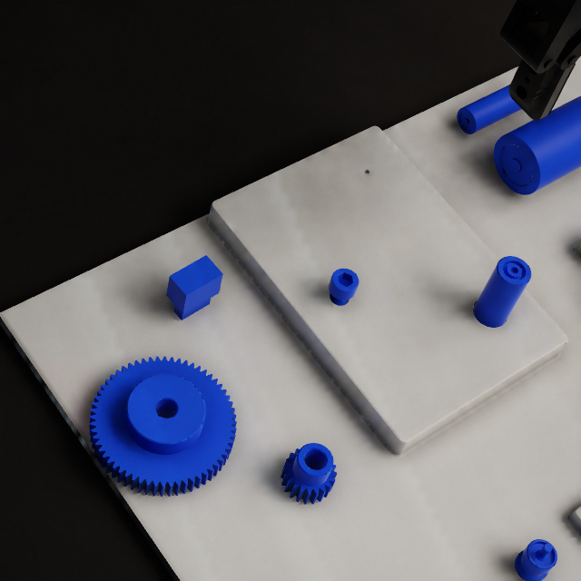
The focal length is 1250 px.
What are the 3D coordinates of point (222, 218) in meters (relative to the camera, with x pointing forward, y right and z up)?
(0.596, -0.032, 0.034)

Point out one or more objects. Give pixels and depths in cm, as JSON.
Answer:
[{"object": "blue rectangular peg", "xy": [203, 282], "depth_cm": 55.9}, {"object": "small blue gear", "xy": [310, 472], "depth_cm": 52.2}, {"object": "larger blue peg", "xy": [514, 271], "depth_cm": 56.6}, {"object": "large blue gear", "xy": [154, 448], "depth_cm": 52.2}, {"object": "blue cylinder", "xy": [488, 112], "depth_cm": 66.4}, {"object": "small blue cylindrical fastener", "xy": [339, 293], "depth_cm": 56.9}]

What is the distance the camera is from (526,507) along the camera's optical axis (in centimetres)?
55.4

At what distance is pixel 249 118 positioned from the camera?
0.661m

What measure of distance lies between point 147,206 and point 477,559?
0.762ft

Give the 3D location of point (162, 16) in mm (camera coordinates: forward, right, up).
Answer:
(691, -71, 151)

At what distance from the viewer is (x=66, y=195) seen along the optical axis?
24.15 inches

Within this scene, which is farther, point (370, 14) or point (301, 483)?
point (370, 14)

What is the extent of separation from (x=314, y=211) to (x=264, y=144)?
0.209 ft

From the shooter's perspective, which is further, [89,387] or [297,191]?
[297,191]

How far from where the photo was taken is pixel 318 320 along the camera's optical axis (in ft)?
1.881

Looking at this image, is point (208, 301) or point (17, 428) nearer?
point (17, 428)

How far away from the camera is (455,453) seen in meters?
0.563

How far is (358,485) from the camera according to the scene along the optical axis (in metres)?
0.546

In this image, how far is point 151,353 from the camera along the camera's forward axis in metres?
0.564

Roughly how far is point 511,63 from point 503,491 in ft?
0.902

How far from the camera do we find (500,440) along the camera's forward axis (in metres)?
0.570

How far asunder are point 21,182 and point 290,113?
148 mm
